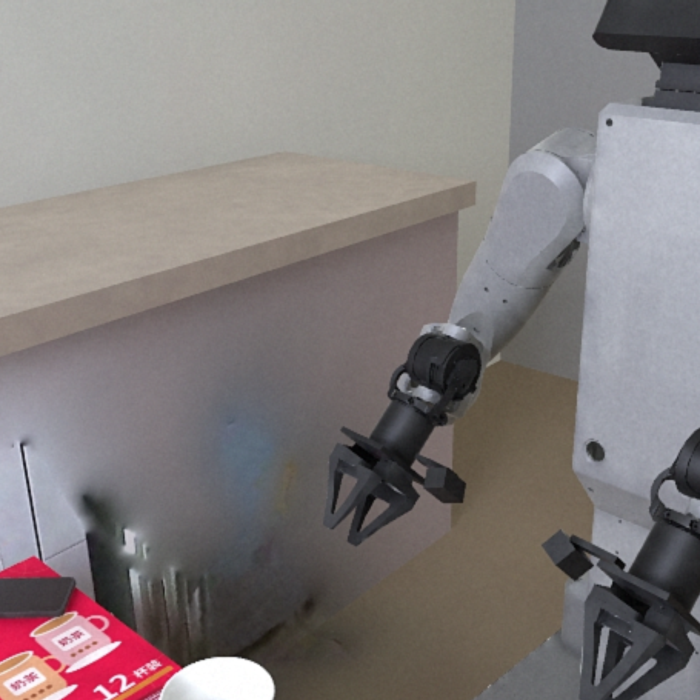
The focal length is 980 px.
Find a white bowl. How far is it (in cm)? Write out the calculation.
Pixel: (196, 694)
Edges: (160, 697), (273, 697)
Span in the image = 273 - 160 = 113 px
Real span: about 11.0 cm
Depth = focal length * real span / span in the image = 980 * 11.0 / 113 = 95.4 cm
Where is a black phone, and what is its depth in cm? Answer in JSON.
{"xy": [59, 594], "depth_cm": 119.2}
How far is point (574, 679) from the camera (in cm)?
149.6
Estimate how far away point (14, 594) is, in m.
1.189
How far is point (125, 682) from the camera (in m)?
1.064
